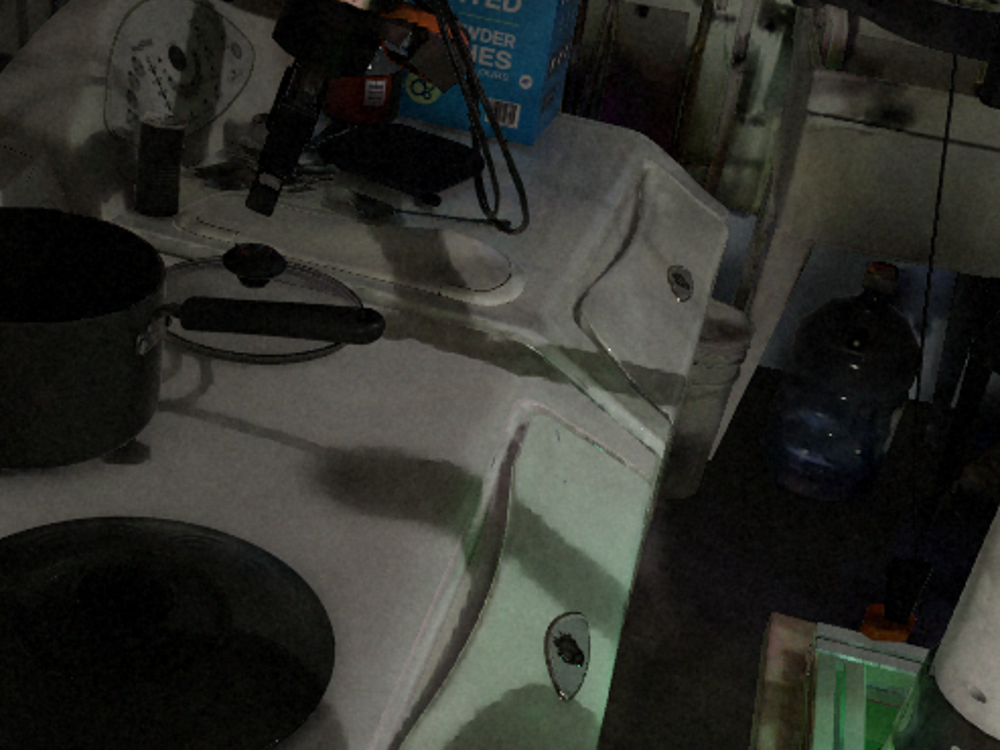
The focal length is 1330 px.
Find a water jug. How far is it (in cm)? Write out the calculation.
Location: (846, 398)
Endpoints: (808, 496), (886, 261)
Size in pixels = sqrt((886 - 808)^2 + (496 - 261)^2) = 248 px
True size: about 50.3 cm
Distance from the camera = focal length * true size / size in pixels = 1330 * 50.3 / 248 = 269.8 cm
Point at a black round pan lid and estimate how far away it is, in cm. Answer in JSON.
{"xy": [201, 641], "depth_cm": 76.3}
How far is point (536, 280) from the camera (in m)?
1.285
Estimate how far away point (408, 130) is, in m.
1.560
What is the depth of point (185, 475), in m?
0.927
